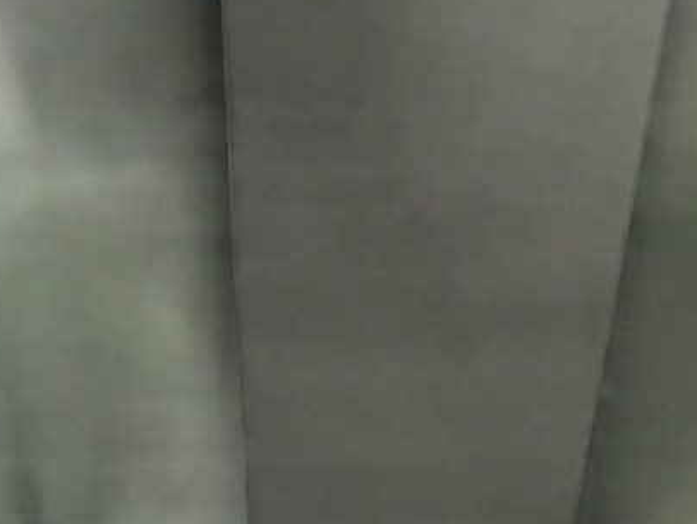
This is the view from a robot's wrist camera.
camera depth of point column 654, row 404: 11.3 cm
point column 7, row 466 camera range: 11.3 cm
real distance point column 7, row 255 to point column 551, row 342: 3.9 cm
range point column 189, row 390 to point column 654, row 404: 3.5 cm
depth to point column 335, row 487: 10.8 cm
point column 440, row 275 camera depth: 9.9 cm
